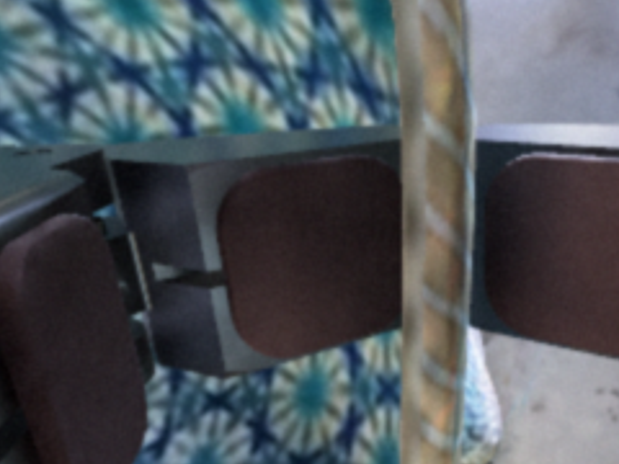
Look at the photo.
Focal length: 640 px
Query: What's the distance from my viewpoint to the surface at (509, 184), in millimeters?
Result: 97 millimeters
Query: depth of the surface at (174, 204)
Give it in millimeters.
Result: 98 millimeters
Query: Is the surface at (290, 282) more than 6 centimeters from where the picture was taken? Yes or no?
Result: yes
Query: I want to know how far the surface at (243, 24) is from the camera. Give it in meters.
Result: 0.19 meters
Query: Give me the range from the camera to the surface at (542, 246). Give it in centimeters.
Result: 10 centimeters
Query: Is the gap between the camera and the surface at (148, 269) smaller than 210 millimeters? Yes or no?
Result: yes
